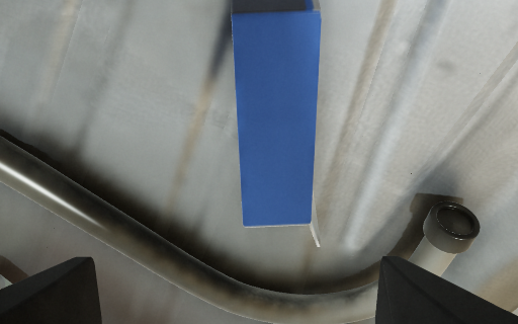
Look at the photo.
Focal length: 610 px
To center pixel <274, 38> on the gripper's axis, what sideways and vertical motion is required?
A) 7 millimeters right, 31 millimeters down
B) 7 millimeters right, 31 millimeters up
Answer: B
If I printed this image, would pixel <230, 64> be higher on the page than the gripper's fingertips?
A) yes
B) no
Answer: A
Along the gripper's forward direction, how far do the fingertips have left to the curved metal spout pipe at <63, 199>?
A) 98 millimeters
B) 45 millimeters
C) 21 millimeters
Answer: A
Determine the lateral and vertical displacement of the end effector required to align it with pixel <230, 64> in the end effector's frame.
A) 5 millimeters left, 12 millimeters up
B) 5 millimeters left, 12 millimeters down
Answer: A
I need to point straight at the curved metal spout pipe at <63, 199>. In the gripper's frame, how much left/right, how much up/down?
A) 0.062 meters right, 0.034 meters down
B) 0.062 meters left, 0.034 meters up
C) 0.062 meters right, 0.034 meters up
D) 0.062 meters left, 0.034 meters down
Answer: D
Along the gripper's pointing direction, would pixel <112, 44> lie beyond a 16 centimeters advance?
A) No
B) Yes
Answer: A
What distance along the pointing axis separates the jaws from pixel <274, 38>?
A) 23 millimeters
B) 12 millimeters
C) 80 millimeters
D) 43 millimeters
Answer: D
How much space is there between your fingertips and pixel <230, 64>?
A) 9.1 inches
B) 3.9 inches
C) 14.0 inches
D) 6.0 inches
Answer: B
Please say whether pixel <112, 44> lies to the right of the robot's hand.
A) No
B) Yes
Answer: A
